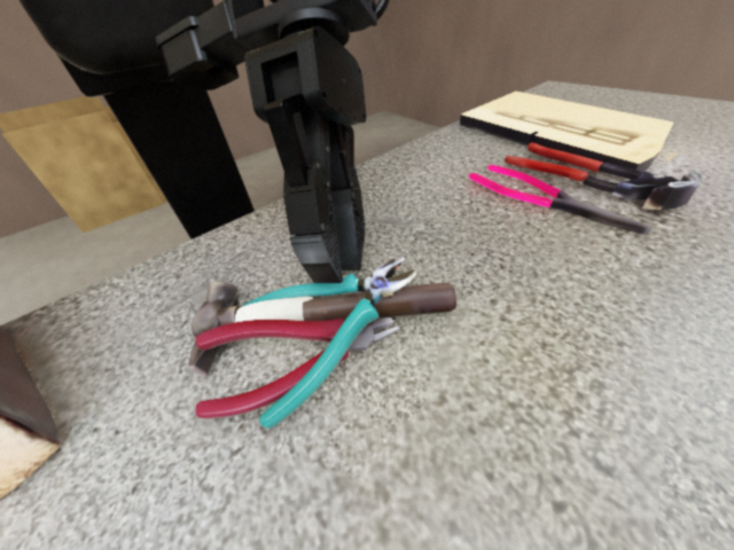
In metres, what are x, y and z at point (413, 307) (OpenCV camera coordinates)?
(0.040, 0.028, 0.259)

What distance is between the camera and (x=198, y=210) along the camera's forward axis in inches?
24.42

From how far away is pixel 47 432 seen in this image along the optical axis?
212mm

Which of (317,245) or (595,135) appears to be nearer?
(317,245)

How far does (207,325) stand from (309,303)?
0.291 ft

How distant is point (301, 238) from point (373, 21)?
163 millimetres

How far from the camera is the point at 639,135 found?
458 mm

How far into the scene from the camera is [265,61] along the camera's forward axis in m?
0.197

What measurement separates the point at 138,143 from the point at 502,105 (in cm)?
67.8

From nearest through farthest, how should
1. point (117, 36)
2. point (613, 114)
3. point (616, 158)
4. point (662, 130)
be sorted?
point (117, 36)
point (616, 158)
point (662, 130)
point (613, 114)

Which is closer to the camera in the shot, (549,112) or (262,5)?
(262,5)

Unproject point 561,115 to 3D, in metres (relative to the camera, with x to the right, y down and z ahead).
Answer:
(0.352, -0.289, 0.546)

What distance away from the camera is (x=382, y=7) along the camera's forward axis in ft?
0.744

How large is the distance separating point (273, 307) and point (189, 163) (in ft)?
1.518

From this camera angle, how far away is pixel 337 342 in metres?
0.226

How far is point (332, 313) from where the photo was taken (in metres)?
0.259

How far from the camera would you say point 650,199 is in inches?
13.58
